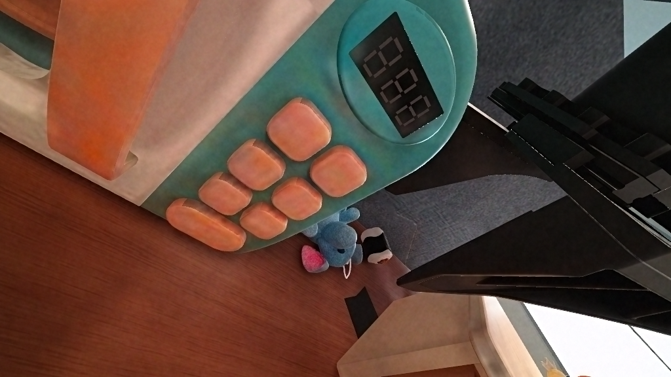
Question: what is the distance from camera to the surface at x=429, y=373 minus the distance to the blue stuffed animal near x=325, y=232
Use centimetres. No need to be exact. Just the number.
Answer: -5

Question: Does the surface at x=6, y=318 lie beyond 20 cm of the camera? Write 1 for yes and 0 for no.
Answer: 0

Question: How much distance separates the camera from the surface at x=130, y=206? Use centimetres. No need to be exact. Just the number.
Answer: 10

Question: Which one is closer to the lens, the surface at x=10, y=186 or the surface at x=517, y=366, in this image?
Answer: surface at x=10, y=186

